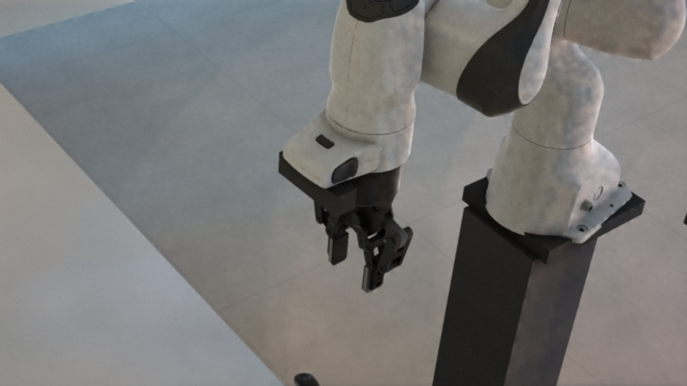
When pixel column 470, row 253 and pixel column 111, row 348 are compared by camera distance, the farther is pixel column 470, row 253.
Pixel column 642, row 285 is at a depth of 2.89 metres.
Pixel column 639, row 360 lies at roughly 2.67 metres from the camera.
